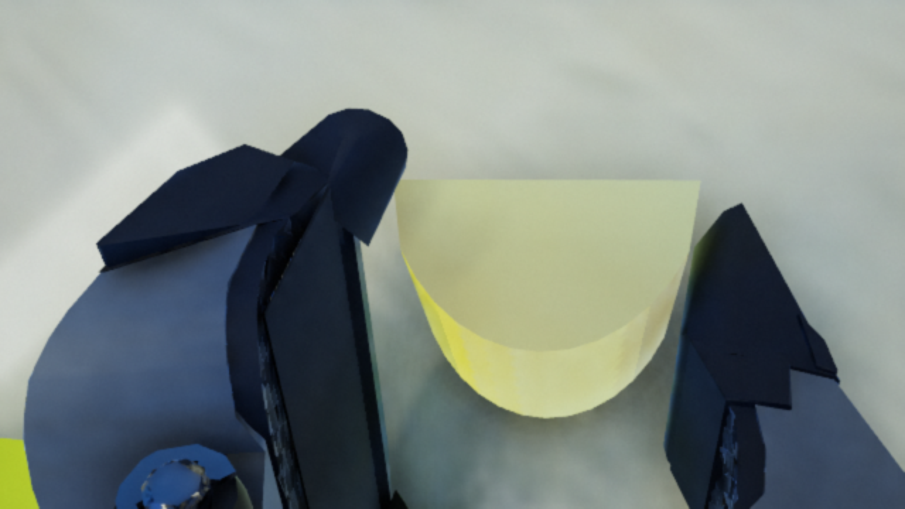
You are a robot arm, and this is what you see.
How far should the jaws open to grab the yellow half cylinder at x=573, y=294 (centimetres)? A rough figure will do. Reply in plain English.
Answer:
To grasp the yellow half cylinder at x=573, y=294, the gripper must open about 3 centimetres.
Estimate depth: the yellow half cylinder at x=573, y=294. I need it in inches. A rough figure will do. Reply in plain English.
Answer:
The distance from the camera to the yellow half cylinder at x=573, y=294 is 4 inches.
